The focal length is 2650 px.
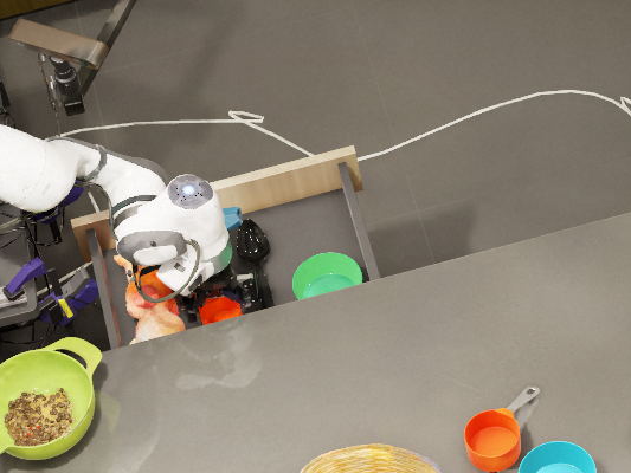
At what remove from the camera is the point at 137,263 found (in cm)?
425.2

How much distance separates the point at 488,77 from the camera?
228.12 inches

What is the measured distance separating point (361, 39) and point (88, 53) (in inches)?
70.50

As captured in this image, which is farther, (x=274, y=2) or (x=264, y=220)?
(x=274, y=2)

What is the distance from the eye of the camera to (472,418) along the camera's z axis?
4.133 meters

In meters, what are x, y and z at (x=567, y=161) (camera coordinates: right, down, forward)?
(0.535, -0.159, 5.626)

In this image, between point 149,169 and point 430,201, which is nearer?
point 149,169

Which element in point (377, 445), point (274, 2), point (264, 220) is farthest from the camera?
point (274, 2)

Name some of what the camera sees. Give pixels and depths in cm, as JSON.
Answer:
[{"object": "black spoon", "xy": [250, 251], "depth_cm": 460.1}, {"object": "orange measuring cup", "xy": [493, 451], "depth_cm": 414.4}, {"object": "lime green mixing bowl", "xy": [0, 387], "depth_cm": 428.8}]

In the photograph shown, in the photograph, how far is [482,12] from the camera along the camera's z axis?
19.385 ft

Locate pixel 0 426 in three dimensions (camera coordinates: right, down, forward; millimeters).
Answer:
(-508, 307, 4275)

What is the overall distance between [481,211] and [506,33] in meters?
0.491

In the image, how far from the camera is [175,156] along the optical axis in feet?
18.972

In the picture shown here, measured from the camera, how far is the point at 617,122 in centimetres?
567.0

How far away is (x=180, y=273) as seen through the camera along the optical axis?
429.7 cm

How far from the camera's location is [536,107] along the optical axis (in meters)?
5.726

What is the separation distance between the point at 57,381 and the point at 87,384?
0.067m

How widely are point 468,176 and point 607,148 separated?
0.302 metres
